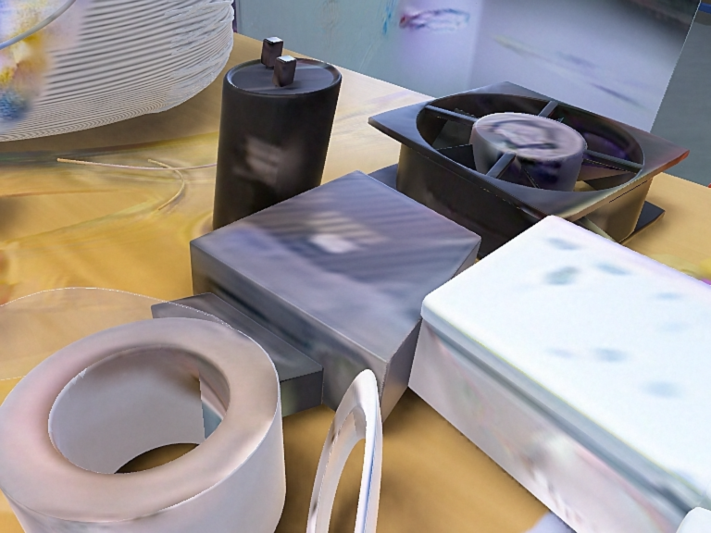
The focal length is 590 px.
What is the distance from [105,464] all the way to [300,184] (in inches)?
5.42

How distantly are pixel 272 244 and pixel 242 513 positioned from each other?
0.327 feet

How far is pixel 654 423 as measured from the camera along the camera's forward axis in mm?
146

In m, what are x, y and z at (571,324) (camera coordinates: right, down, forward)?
(0.065, 0.017, 0.176)

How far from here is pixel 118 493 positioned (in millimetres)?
123

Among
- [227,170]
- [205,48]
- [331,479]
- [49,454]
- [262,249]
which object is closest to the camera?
[49,454]

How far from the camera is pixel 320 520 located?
5.62 inches

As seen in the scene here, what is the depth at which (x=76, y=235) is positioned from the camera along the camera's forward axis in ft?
0.90

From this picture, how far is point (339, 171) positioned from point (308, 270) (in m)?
0.15

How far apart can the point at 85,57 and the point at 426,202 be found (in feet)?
0.63

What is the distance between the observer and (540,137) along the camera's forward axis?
30.1 centimetres

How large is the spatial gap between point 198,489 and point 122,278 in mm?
147

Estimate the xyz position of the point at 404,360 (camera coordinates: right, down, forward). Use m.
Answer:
(0.015, 0.030, 0.186)

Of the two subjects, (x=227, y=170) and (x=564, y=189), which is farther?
(x=564, y=189)

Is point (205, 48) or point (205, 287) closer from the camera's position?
point (205, 287)

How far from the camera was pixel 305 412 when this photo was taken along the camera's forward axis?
198mm

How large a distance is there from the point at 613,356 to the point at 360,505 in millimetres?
89

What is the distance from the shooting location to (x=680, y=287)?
19.4cm

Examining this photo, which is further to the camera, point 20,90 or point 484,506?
point 20,90

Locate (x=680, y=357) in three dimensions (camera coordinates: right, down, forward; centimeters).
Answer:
(9.2, 2.6, 16.6)

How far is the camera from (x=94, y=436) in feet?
0.53

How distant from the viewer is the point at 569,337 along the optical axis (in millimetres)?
171

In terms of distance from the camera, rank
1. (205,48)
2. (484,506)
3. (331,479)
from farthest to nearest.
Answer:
1. (205,48)
2. (484,506)
3. (331,479)
